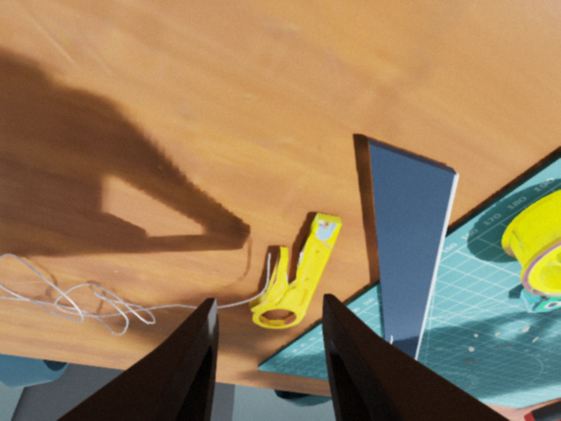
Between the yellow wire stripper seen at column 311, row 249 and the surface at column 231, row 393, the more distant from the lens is the surface at column 231, row 393.
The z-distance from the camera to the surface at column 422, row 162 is 10.6 cm.
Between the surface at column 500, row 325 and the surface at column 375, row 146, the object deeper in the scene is the surface at column 500, row 325.
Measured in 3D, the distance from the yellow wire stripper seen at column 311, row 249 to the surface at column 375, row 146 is 5.2 cm.
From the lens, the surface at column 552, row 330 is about 21.2 cm away.
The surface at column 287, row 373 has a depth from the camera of 24.9 cm.
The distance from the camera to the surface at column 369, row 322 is 19.3 cm.
